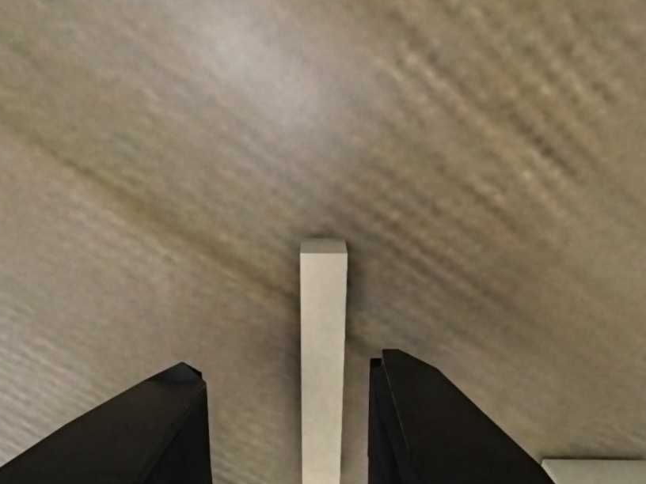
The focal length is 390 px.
Is the gap between the camera and the light wooden square stick seen at (315, 304) smaller than 10 centimetres? Answer yes or no.
Yes.

i need the depth for the surface at (435, 197)
~8.6 centimetres.

What distance separates the surface at (110, 313) from the camera?
~9.4 centimetres.

